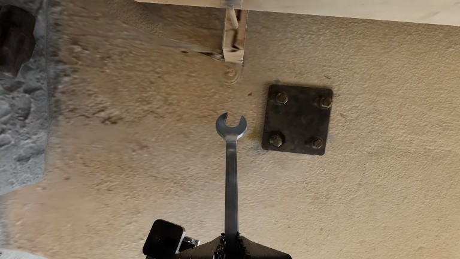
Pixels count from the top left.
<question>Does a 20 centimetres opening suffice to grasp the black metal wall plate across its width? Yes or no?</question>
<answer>yes</answer>
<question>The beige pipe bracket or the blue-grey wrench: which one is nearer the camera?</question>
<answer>blue-grey wrench</answer>
